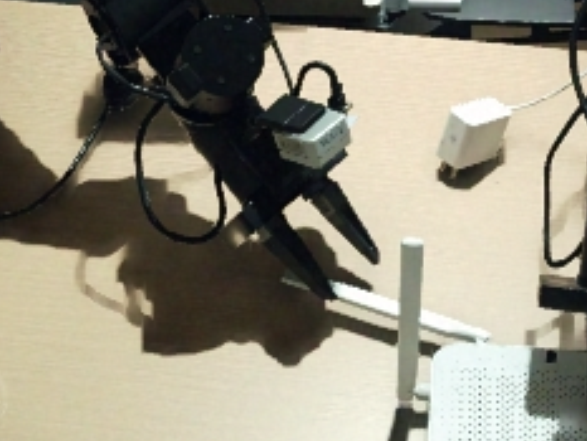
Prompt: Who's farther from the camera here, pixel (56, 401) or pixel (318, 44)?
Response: pixel (318, 44)

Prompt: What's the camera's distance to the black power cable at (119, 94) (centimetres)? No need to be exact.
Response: 108

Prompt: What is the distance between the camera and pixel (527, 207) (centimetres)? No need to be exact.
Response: 99

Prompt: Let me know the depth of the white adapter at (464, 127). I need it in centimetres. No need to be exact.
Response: 98

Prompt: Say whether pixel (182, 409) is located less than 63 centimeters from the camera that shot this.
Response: No.

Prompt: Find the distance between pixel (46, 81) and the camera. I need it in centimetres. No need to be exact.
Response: 112

